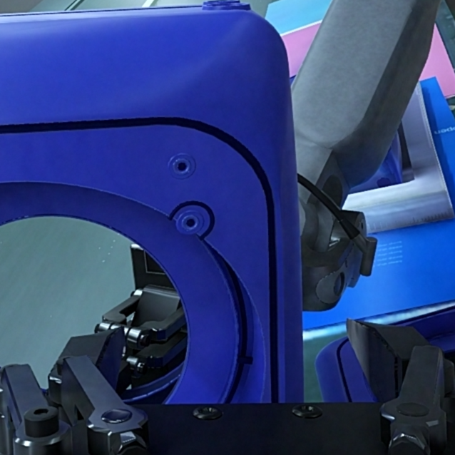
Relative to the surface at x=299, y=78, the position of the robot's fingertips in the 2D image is lower.
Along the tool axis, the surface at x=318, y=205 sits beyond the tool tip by 11.0 in.
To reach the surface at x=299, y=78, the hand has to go right.
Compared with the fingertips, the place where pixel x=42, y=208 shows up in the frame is higher.
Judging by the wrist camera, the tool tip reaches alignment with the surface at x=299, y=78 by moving up.
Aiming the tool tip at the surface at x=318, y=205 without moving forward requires 3.0 in to the right and 0.3 in up.
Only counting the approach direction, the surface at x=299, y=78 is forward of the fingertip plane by 12.2 in.
